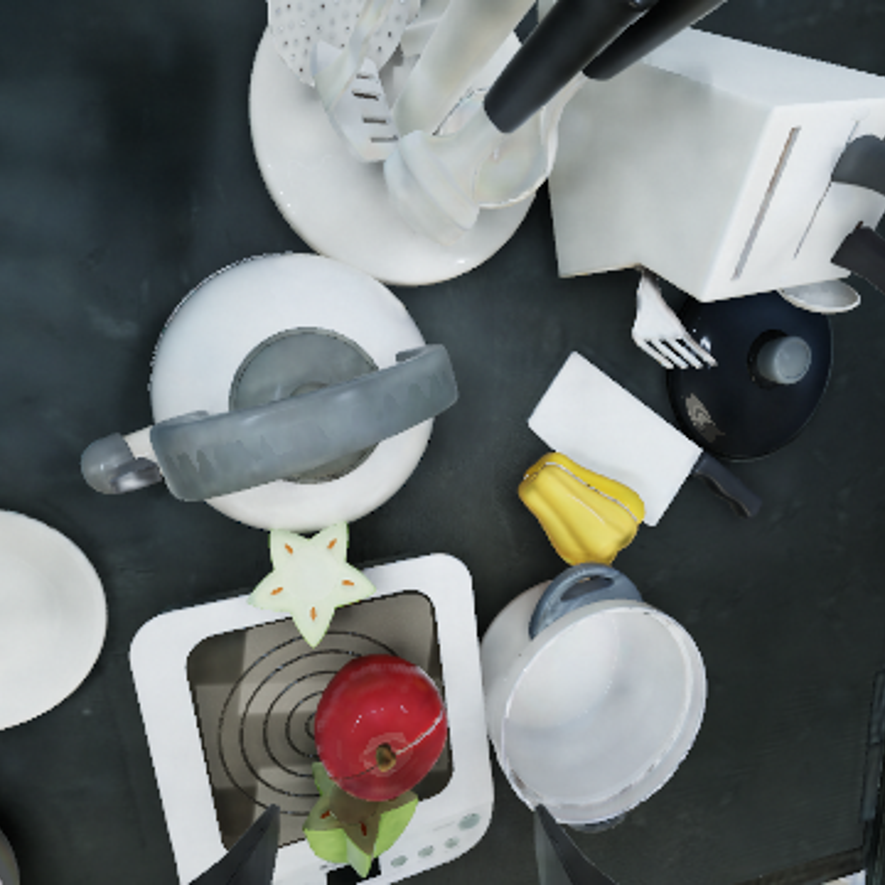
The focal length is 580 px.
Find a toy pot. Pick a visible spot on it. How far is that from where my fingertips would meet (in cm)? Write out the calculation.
Where the fingertips would meet: pixel (407, 826), depth: about 16.6 cm
Toy pot: pixel (603, 731), depth: about 33.8 cm
Forward = object depth - fingertip depth = 33.8 - 16.6 = 17.2 cm
Right of the fingertips: about 11.1 cm
Down from the fingertips: about 5.9 cm
Distance = sqrt(forward^2 + right^2 + down^2) = sqrt(17.2^2 + 11.1^2 + 5.9^2) = 21.3 cm
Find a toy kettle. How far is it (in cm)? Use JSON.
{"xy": [271, 443], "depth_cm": 15.7}
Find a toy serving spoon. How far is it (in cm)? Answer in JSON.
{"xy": [436, 175], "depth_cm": 20.7}
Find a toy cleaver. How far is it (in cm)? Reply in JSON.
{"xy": [613, 416], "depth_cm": 32.1}
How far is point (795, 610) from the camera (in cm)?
38.9
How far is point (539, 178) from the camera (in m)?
0.227
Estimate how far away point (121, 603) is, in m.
0.268
